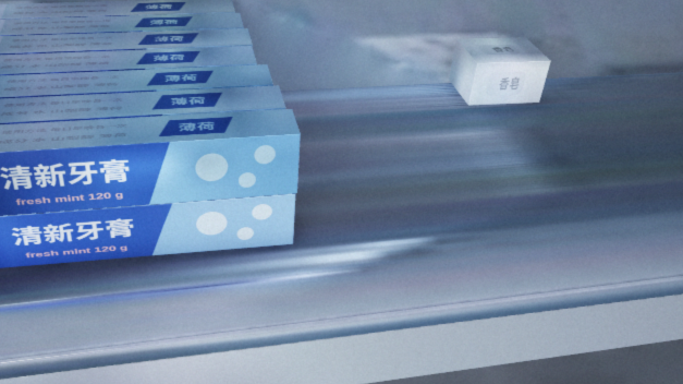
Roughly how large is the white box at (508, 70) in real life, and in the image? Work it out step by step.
Physical size ≈ 8.5 cm
Edges: (449, 72), (547, 70)
Size in the image = √((547 - 449)² + (72 - 70)²) = 98 px
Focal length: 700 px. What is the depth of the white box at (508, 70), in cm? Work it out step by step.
Distance = focal length × physical size / size in the image = 700 × 8.5 / 98 = 60.7 cm
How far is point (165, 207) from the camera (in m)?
0.400
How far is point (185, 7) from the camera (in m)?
0.534
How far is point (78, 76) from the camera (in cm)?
43.2
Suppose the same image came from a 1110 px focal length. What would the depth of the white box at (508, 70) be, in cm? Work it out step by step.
Distance = focal length × physical size / size in the image = 1110 × 8.5 / 98 = 96.3 cm
